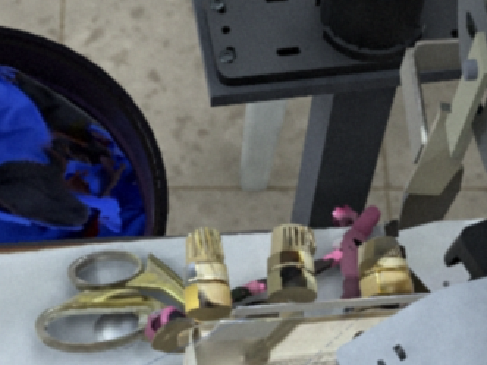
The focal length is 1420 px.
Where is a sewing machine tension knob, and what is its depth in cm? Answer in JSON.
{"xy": [201, 270], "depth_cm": 57.6}
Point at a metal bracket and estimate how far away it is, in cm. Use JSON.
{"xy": [436, 185], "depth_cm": 58.6}
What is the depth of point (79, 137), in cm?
127.9
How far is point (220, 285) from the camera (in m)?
0.575
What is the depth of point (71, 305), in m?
0.765
